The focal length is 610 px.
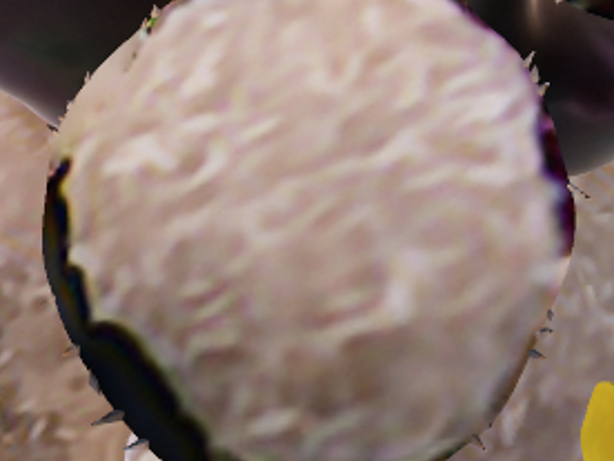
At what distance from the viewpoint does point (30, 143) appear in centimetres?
22.3

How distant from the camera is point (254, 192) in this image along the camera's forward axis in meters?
0.107

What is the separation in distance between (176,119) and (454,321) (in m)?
0.061

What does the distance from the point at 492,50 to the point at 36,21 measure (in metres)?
0.107

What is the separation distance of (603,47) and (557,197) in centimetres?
5.3

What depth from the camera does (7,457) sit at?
0.197m

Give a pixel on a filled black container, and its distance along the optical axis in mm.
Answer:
(276, 239), 104 mm

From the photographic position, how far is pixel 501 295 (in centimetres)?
10.4

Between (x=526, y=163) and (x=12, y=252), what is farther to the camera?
(x=12, y=252)

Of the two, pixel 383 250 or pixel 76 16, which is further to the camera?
pixel 76 16

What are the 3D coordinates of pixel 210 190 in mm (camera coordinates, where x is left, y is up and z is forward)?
(17, 7, 108)

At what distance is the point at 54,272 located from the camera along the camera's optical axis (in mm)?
109

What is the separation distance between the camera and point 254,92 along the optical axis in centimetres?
11.5

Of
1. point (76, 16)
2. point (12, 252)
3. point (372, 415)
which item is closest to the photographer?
point (372, 415)

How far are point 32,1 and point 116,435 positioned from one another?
0.135 metres

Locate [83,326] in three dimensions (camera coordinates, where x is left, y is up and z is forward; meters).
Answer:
(0.039, -0.017, 0.106)

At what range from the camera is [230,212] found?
0.349ft

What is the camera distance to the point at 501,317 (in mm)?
104
